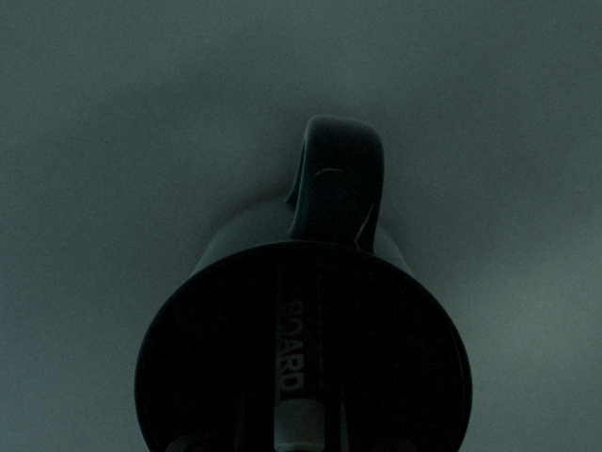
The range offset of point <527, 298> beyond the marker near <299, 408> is 76 mm.
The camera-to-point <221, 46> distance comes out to 250 mm.
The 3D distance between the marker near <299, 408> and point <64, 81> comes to 163 mm.
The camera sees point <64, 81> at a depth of 254 mm.
